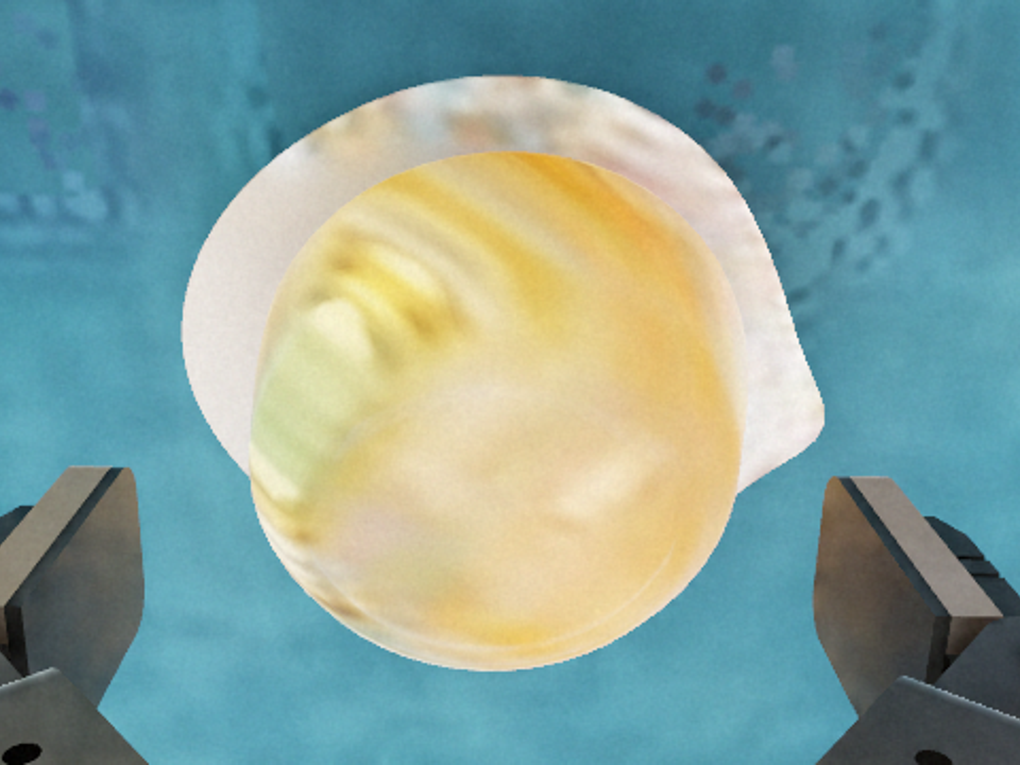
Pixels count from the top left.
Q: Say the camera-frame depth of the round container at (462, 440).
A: 14.8 cm.
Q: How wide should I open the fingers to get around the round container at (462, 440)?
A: 8.5 cm.
